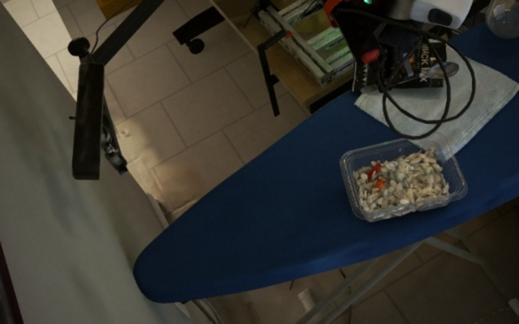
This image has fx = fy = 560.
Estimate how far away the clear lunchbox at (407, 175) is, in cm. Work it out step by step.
Real size ≈ 18.6 cm
Edge pixels: (346, 190), (458, 163)
Apparent size = √((458 − 346)² + (190 − 163)²) = 115 px
Depth = focal length × real size ÷ apparent size = 560 × 18.6 ÷ 115 = 90.6 cm
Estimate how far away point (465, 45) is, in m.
1.143
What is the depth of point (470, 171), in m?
0.981
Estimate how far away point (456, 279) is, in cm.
178.8
